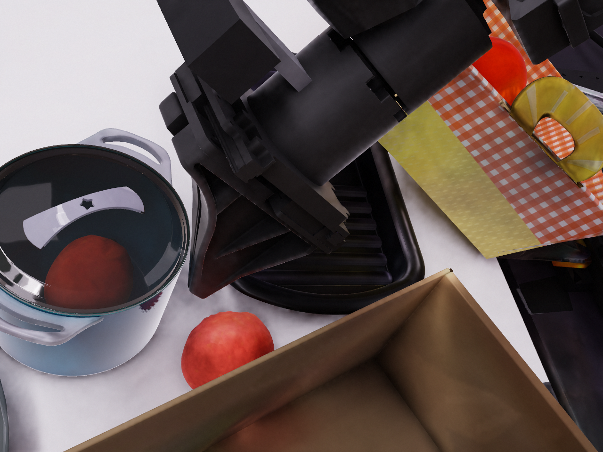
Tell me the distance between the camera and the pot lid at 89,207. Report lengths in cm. I'd estimate 38.0 centimeters.
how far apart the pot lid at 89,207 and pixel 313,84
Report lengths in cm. My estimate is 14.3 centimeters.
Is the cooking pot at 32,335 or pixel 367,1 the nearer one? Pixel 367,1 is closer.
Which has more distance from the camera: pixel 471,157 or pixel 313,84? Farther: pixel 471,157
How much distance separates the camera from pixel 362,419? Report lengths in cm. Around 45.0 centimeters.
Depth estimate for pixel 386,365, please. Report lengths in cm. About 47.1 centimeters.
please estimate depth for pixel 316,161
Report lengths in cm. Its depth is about 32.9 centimeters.
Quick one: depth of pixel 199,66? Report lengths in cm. Close to 25.3 centimeters.
